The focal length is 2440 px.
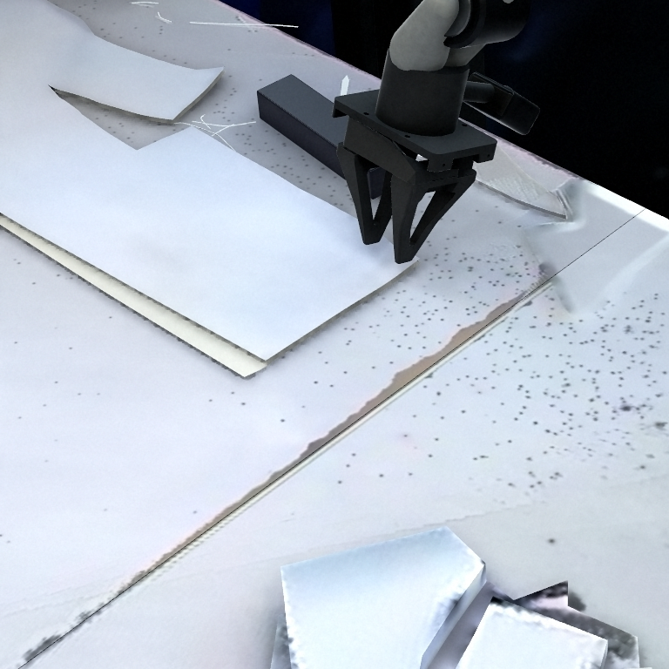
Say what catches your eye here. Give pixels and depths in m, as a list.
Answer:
- small white scrap (503, 172): 1.812 m
- cream sheet (246, 368): 1.663 m
- white fabric sheet (74, 178): 1.844 m

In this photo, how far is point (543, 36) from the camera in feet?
11.060

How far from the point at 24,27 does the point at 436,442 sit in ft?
2.030

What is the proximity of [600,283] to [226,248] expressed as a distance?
10.64 inches

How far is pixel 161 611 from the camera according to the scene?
1.497 metres

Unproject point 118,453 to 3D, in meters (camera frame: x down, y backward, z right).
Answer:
(0.078, -1.611, -0.143)

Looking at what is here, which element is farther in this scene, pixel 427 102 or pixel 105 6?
pixel 105 6

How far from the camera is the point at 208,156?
185.2 cm

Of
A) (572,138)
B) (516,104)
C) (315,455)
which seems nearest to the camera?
(315,455)

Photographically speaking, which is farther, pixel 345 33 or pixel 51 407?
pixel 345 33

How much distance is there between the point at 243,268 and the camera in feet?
5.716

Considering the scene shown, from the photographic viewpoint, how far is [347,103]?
167.5 centimetres

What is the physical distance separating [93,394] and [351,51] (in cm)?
77.2

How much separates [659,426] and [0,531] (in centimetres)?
43.1

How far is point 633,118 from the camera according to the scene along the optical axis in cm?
320.3

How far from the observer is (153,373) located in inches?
65.79

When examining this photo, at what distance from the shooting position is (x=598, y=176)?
311.3 centimetres

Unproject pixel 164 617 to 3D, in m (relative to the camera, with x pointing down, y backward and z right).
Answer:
(0.173, -1.493, -0.104)
